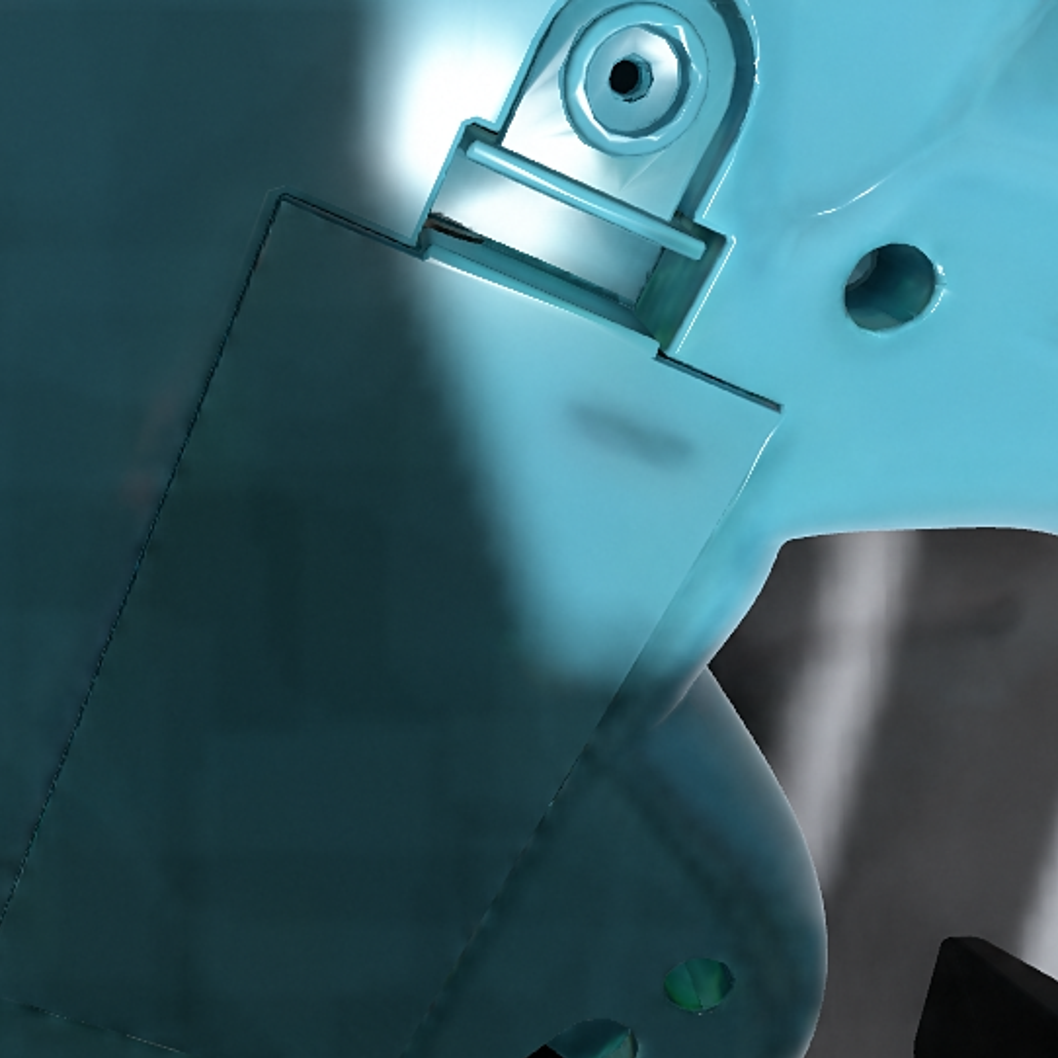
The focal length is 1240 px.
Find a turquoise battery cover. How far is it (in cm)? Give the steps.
Pixel: (225, 791)
Endpoints: (189, 435), (661, 617)
Size in the image = sqrt((661 - 189)**2 + (617 - 435)**2) = 506 px
True size ~ 3.0 cm
Depth = focal length * true size / size in the image = 1240 * 3.0 / 506 = 7.4 cm
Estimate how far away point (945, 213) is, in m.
0.066
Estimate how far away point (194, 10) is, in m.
0.061
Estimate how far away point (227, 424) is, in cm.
7.0
